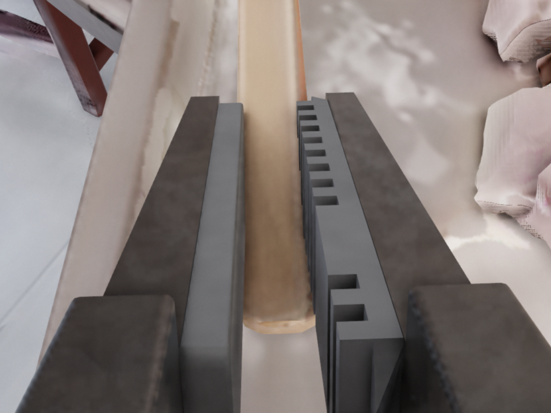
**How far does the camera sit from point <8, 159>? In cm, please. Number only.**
104.4

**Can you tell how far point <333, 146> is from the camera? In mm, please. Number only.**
77

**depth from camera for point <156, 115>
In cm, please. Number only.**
14.8

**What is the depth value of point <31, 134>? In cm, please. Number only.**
106.3

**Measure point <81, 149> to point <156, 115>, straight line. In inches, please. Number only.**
36.9

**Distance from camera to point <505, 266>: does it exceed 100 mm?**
Yes.

